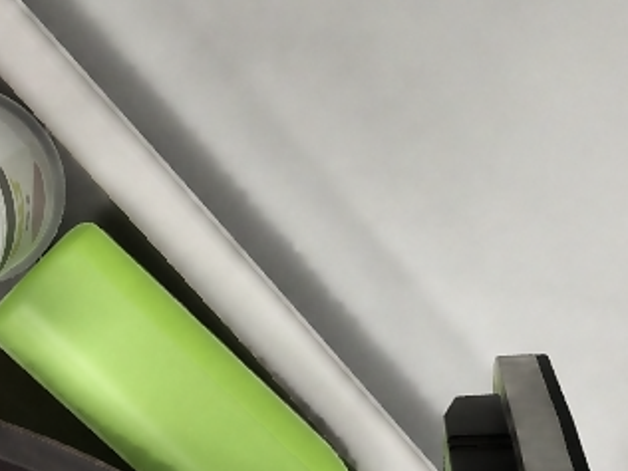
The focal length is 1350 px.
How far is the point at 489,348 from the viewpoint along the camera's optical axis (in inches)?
12.90

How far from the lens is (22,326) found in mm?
273

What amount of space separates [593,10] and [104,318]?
132mm

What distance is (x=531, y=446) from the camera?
13.9cm

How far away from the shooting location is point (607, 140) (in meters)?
0.318

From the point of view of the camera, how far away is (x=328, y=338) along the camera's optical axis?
327 mm

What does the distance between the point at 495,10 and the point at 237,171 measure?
7.0 cm

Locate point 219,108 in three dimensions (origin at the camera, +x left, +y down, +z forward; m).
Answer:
(0.022, -0.029, 0.316)

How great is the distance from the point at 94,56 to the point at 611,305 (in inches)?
5.34

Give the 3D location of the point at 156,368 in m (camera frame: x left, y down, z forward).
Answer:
(0.033, 0.028, 0.278)

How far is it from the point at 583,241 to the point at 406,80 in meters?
0.057

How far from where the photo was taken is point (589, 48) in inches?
12.38

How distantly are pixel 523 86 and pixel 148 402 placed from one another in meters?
0.114

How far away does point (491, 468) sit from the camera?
0.466ft

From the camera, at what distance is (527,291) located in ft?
1.067

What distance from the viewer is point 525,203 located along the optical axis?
12.64 inches

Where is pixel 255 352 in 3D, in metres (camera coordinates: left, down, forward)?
(0.013, 0.026, 0.298)
